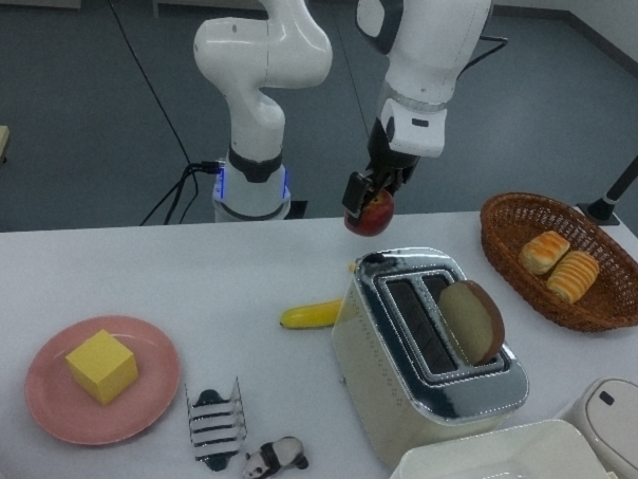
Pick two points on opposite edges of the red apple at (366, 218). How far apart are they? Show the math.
True span ≈ 8.3 cm
Edge pixels: (347, 228), (395, 204)
Apparent span = √((395 - 347)² + (228 - 204)²) = 54 px
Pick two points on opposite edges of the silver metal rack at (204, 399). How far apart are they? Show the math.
True span ≈ 11.5 cm
Edge pixels: (212, 389), (223, 470)
Apparent span = √((223 - 212)² + (470 - 389)²) = 82 px
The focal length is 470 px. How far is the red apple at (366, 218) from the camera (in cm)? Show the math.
Distance from the camera = focal length · true span / apparent span = 470 · 8.3 / 54 = 72.2 cm
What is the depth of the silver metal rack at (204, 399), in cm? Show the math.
Distance from the camera = focal length · true span / apparent span = 470 · 11.5 / 82 = 65.9 cm
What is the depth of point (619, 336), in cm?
85.3
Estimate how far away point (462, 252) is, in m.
0.934
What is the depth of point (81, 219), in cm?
188.1
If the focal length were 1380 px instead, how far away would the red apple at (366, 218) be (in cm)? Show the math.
Distance from the camera = focal length · true span / apparent span = 1380 · 8.3 / 54 = 212.1 cm
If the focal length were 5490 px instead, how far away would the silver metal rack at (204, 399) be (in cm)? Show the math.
Distance from the camera = focal length · true span / apparent span = 5490 · 11.5 / 82 = 769.9 cm
